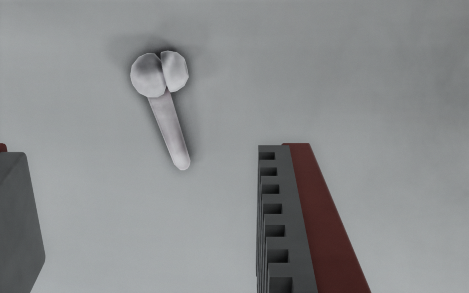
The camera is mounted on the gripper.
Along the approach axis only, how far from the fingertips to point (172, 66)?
3.4 centimeters

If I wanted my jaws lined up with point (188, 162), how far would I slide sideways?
0.2 centimeters to the right

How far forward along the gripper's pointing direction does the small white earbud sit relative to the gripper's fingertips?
3.4 centimeters

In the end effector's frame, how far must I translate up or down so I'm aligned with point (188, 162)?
1.6 centimeters down

